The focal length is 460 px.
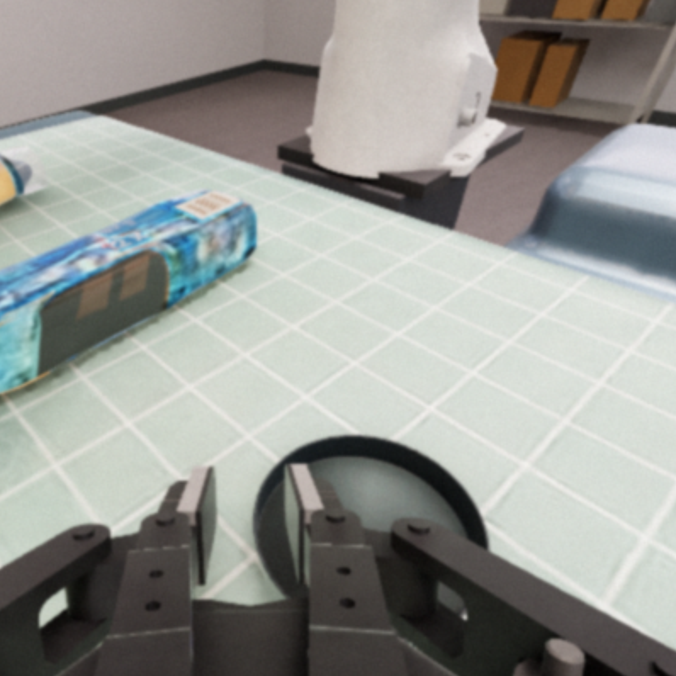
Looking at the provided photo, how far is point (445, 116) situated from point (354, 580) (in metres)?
0.448

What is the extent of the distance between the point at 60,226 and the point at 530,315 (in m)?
0.360

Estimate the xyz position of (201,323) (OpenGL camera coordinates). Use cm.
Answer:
(-8.8, 0.6, -27.8)

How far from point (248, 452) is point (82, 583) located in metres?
0.118

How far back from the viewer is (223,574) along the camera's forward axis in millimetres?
154

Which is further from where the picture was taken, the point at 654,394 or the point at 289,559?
the point at 654,394

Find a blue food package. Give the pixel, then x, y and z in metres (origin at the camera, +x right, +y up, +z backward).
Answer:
(111, 265), at (-0.127, 0.038, -0.241)

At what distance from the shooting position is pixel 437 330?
11.58 inches

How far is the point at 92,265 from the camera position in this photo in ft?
0.782

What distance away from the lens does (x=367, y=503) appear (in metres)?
0.185

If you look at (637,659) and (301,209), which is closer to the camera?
(637,659)

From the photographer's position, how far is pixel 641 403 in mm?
259

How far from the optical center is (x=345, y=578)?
0.076 metres

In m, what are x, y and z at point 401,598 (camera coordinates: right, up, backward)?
(0.013, -0.060, -0.102)

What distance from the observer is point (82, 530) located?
9.0 centimetres

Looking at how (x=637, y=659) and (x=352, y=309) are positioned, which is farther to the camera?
(x=352, y=309)

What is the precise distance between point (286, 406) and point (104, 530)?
0.454ft

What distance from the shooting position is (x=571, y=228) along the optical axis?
51.1 centimetres
